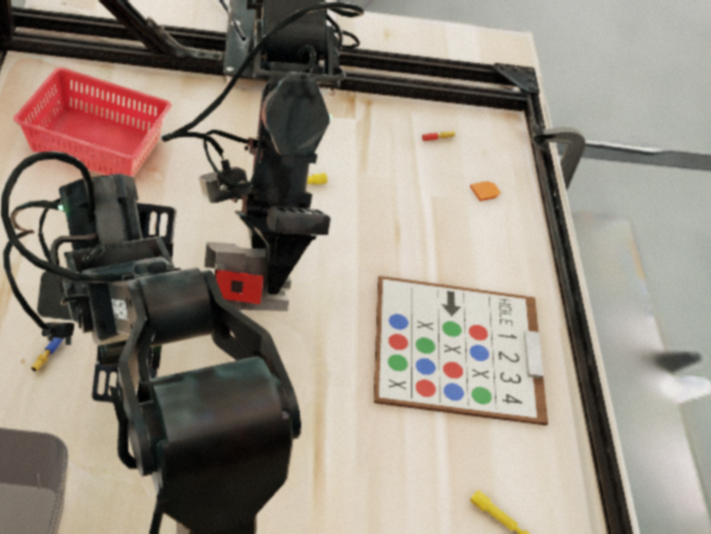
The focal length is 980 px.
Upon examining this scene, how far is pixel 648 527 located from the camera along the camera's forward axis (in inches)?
75.95

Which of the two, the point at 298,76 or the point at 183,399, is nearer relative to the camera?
the point at 183,399

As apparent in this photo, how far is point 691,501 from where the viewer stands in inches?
78.17

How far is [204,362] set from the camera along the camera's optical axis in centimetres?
100.9

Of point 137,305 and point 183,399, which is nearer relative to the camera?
point 183,399

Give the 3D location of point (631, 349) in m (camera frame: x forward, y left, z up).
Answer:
(2.228, -0.624, -0.186)

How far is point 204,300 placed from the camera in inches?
21.36

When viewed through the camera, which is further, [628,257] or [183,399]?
[628,257]

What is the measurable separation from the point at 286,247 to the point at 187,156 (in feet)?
0.974

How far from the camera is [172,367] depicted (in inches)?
39.33

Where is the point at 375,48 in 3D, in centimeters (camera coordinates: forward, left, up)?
(141.7, -2.9, 31.6)

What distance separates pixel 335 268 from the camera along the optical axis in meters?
1.124

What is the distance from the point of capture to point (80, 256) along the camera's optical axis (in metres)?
0.748

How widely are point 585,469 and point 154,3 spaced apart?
886mm

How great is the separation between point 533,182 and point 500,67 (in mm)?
210

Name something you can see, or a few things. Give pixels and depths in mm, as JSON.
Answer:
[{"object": "red basket", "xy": [90, 146], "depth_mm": 1112}, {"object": "yellow peg", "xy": [485, 502], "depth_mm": 939}, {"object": "chart", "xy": [435, 329], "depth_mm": 1081}]

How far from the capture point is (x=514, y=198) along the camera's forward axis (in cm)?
125.2

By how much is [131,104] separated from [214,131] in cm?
29.5
